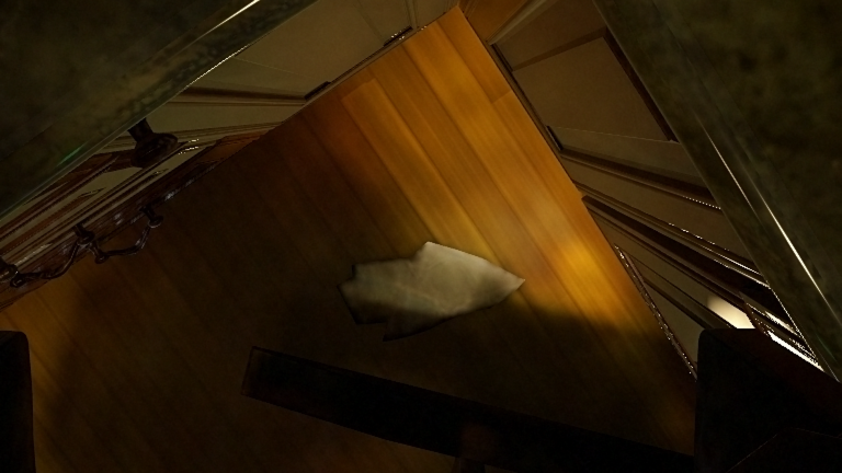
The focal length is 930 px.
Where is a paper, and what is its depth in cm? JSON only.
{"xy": [427, 286], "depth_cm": 132.5}
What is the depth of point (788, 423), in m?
0.089
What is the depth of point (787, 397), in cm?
8.9
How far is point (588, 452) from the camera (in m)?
1.227
